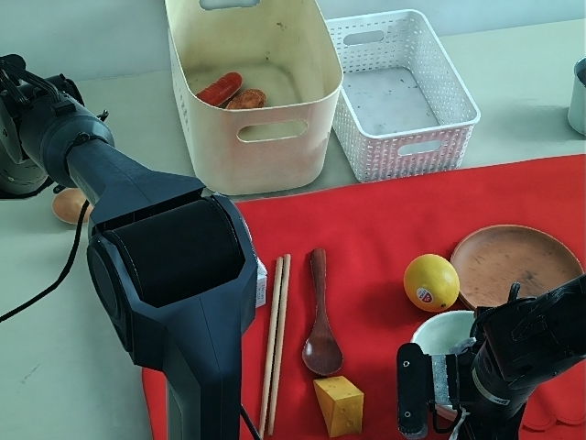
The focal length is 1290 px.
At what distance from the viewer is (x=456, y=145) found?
150.3 centimetres

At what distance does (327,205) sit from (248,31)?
28.5 centimetres

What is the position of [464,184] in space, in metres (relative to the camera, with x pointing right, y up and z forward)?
(0.201, 0.041, 1.516)

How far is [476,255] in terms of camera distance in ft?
4.740

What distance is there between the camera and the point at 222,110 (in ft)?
4.533

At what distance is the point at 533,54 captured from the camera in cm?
171.0

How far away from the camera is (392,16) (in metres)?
1.609

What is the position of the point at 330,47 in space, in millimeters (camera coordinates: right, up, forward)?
(43, 197, 1476)

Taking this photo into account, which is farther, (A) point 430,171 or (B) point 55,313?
(A) point 430,171

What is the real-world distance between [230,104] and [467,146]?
0.964 feet

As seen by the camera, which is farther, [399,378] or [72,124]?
[399,378]

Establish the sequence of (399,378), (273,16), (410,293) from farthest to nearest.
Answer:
(273,16) → (410,293) → (399,378)

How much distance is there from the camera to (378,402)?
130.4 centimetres

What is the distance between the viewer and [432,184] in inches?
59.26

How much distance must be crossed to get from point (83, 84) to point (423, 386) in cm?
68.6

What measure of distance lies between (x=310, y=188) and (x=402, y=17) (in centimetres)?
26.6

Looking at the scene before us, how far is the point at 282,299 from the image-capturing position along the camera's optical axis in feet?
4.530
